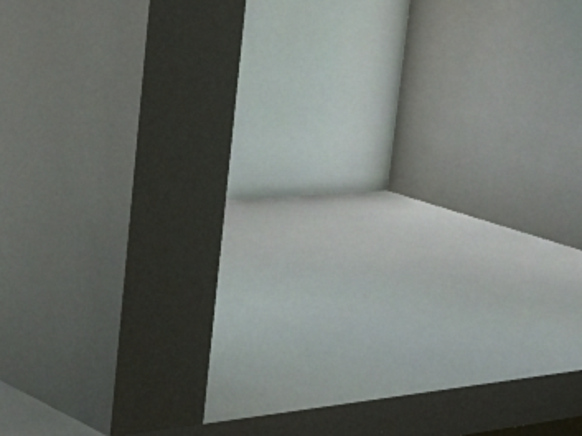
[request] Checking: how far is the spot at (17, 364) from my camera right now? A rough figure will do.
[reply] About 66cm
[request] am i right that the spot at (277, 126) is further from camera than the spot at (14, 68)
True or false?
[reply] True
[request] need distance the spot at (482, 369) to the spot at (264, 316)
A rough figure will do.
[reply] About 9cm
[request] Length of the straight line joining the spot at (426, 421) and the spot at (14, 68)? A rough figure will do.
[reply] About 19cm
[request] The spot at (223, 421) — depth? A rough figure will do.
[reply] About 65cm
[request] How far into the scene is the spot at (482, 369), counting from the camera? A rough figure will do.
[reply] About 75cm
